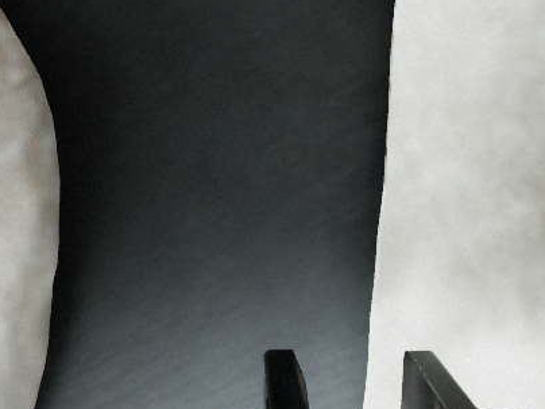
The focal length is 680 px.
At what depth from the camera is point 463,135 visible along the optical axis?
0.556 ft

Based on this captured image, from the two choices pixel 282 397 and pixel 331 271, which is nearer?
pixel 282 397

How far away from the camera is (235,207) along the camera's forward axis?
214mm

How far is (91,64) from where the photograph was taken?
0.739 ft

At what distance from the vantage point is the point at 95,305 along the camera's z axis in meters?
0.243

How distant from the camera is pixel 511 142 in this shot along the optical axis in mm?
164

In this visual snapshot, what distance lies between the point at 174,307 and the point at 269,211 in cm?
5.0

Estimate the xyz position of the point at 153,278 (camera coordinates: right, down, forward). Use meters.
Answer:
(-0.041, 0.026, 0.231)

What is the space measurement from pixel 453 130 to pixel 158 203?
0.330 feet

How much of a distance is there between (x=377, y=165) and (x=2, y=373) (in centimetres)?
12.6

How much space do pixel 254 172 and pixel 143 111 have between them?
4.4cm

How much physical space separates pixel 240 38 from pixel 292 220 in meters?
0.057

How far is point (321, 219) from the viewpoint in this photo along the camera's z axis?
203 millimetres

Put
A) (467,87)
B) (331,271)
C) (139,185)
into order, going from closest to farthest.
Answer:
1. (467,87)
2. (331,271)
3. (139,185)

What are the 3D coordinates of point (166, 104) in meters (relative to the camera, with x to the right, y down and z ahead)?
(-0.034, -0.032, 0.217)

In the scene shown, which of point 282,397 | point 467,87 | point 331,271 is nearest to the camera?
point 282,397

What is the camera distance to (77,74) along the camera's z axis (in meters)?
0.228

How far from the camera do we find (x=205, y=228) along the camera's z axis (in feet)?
0.719

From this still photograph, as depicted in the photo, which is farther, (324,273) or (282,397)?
(324,273)

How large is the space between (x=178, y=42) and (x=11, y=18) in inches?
2.73

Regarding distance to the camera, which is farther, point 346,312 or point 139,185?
point 139,185

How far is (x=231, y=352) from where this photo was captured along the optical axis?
224 mm

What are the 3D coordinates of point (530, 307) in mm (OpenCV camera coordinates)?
(64, 26, 173)
